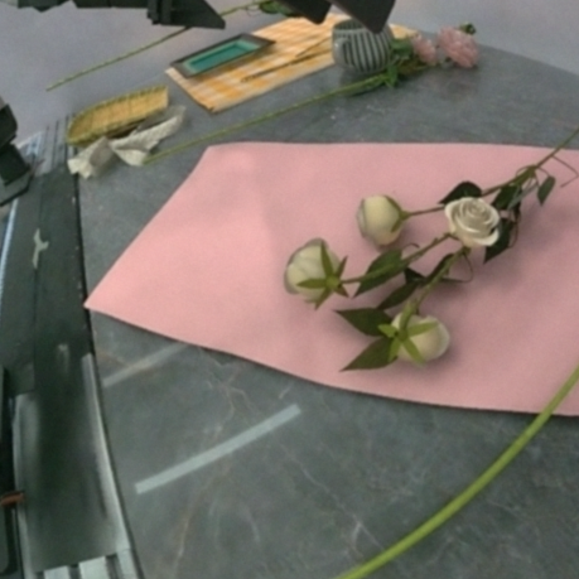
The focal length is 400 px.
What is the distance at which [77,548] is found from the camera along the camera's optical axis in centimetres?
19.9

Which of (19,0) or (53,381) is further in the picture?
(19,0)

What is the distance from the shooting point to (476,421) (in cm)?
21.4

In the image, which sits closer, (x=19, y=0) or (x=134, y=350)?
(x=134, y=350)

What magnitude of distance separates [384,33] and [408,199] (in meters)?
0.340

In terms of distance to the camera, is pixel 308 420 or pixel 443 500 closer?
pixel 443 500

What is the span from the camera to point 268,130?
499 mm

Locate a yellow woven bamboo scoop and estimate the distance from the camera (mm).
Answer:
[120, 114], 690 mm

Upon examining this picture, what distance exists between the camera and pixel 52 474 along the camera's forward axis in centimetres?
23.8

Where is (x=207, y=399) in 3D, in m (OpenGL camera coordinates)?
(-0.054, -0.076, -0.265)

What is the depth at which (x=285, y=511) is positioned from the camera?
0.677 ft

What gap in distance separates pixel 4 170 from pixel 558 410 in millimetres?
840

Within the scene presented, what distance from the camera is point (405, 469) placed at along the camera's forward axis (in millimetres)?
208

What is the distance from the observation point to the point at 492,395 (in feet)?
0.701

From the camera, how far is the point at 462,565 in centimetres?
16.4

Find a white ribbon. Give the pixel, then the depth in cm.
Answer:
(97, 155), 53.8 cm

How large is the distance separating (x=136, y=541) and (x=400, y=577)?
0.151m

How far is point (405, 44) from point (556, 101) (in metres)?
0.240

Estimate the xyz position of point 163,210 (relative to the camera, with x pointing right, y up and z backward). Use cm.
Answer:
(-14.0, 8.8, -42.6)
